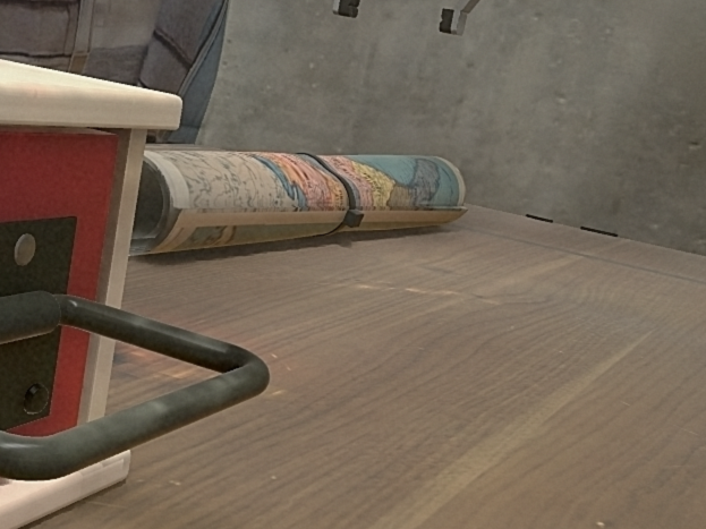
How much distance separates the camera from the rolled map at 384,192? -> 0.90 m
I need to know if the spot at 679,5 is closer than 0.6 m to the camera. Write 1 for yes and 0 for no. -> 0
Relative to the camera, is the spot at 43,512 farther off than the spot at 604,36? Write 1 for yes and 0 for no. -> 0
